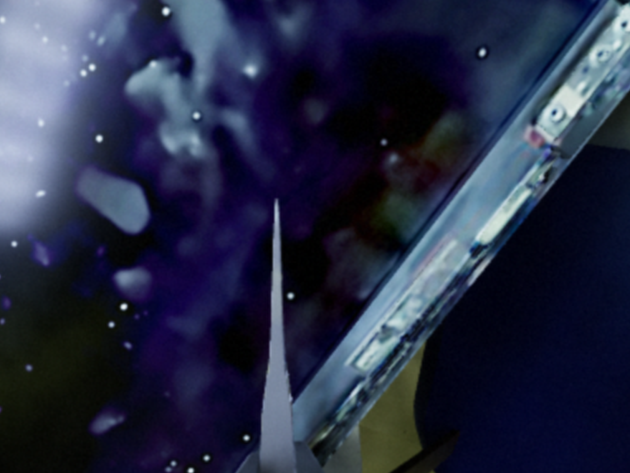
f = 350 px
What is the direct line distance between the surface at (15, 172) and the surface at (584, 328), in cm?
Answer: About 65.7 cm
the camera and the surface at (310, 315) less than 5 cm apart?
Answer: No
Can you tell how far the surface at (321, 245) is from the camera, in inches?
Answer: About 3.8 in
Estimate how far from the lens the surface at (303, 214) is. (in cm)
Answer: About 9.5 cm
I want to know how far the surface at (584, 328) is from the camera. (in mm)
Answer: About 534 mm
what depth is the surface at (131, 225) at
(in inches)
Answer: About 3.6 in
